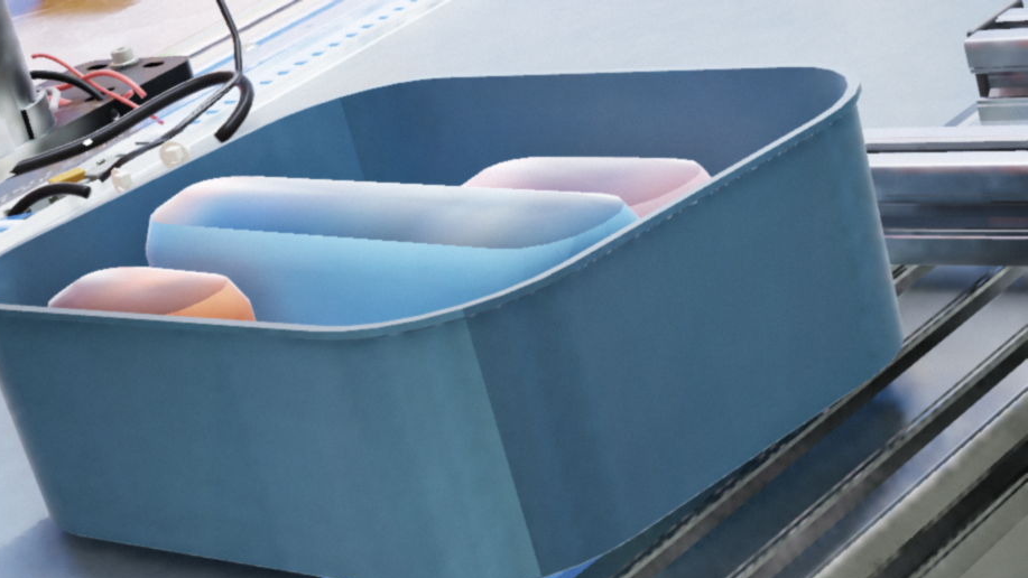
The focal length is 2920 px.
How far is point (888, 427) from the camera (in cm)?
72.2
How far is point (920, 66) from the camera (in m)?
0.97
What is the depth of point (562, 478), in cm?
65.1
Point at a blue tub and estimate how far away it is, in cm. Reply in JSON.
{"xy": [489, 441], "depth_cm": 64.5}
